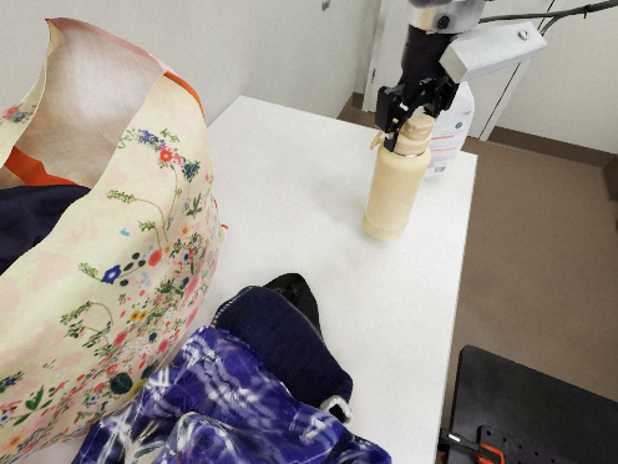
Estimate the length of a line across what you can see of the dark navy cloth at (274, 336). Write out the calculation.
Physical size ≈ 24.5 cm
Edge pixels: (232, 298), (348, 402)
Size in the image = √((348 - 232)² + (402 - 298)²) = 156 px
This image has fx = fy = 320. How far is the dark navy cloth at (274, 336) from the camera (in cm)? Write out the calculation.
Depth = focal length · physical size / size in the image = 320 · 24.5 / 156 = 50.3 cm
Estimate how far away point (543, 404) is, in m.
0.586
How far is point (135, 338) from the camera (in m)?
0.420
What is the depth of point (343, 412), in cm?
47.9
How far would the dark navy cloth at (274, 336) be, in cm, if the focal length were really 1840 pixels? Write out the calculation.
Depth = focal length · physical size / size in the image = 1840 · 24.5 / 156 = 289.0 cm
